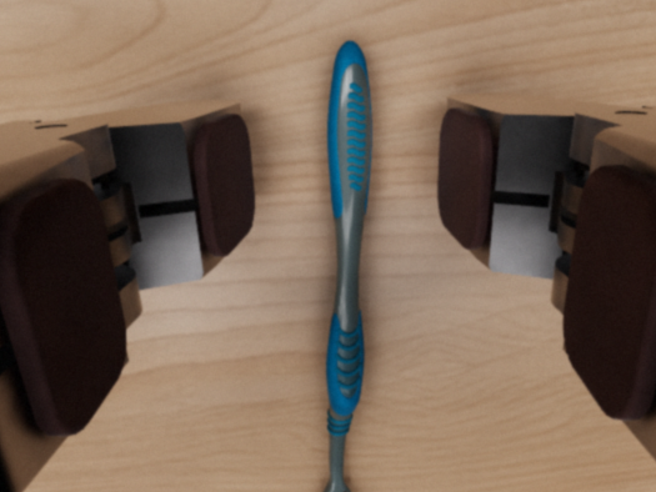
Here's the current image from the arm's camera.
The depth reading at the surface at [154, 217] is 4 inches.
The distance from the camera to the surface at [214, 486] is 8 inches.
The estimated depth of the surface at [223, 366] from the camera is 7 inches.
